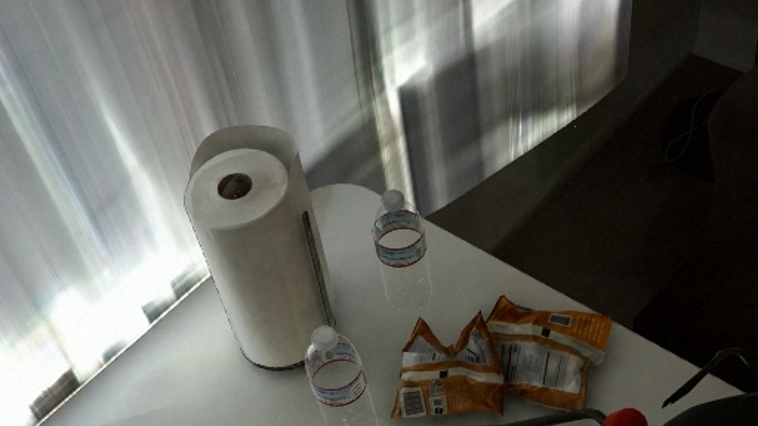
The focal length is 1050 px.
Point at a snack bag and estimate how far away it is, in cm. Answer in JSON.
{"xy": [551, 349], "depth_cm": 127.6}
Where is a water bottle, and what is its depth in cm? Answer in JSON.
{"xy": [359, 419], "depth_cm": 124.0}
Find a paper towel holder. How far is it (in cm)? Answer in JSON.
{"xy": [310, 234], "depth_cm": 124.2}
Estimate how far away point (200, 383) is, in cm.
139.2
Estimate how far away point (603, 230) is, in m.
2.364
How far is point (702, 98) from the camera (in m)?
2.514
